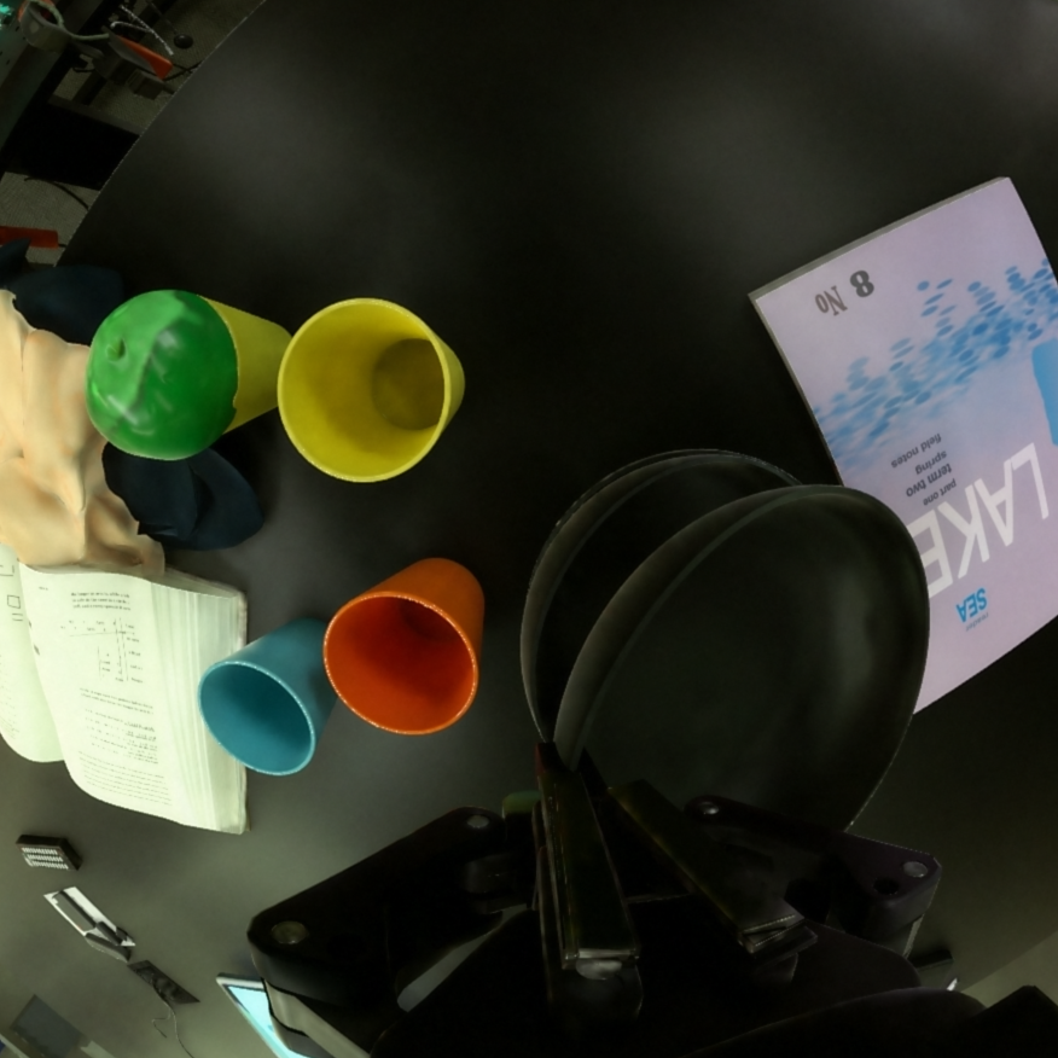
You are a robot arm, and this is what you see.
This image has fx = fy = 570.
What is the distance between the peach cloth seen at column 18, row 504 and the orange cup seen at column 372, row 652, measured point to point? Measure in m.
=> The peach cloth seen at column 18, row 504 and the orange cup seen at column 372, row 652 sit about 0.259 meters from each other.
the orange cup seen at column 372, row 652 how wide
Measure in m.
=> A gripper closing on the orange cup seen at column 372, row 652 needs an opening of about 0.076 meters.
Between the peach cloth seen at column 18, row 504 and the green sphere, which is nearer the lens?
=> Of the green sphere and the peach cloth seen at column 18, row 504, the camera is closer to the green sphere.
